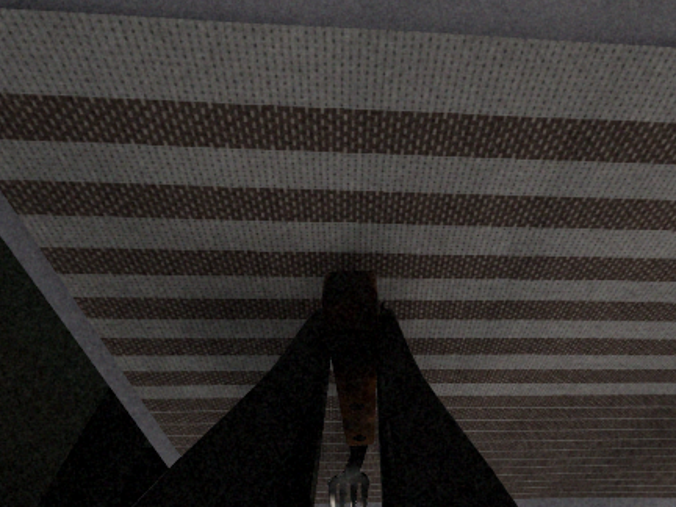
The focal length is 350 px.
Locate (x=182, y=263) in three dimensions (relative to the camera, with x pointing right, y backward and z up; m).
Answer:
(-0.050, -0.121, -0.004)

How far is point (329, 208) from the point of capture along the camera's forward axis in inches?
4.13

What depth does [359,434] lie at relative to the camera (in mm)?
139

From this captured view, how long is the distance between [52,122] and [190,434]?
0.17 m

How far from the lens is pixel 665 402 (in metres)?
0.17

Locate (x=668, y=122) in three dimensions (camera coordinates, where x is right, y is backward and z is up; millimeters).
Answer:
(88, -83, 34)

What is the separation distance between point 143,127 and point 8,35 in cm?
2.8

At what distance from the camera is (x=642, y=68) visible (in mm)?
77

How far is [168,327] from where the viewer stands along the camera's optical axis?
141 mm

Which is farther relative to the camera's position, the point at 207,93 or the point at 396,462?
the point at 207,93

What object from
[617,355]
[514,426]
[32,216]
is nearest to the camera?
[32,216]

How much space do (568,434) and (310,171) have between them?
0.21 meters

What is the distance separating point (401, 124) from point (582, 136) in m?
0.05

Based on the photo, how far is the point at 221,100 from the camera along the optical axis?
0.09 meters

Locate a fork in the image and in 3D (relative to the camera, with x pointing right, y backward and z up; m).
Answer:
(346, 329), at (0.003, -0.095, -0.021)

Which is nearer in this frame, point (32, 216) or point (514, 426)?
point (32, 216)

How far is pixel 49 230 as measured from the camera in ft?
0.38

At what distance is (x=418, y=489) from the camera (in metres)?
0.05
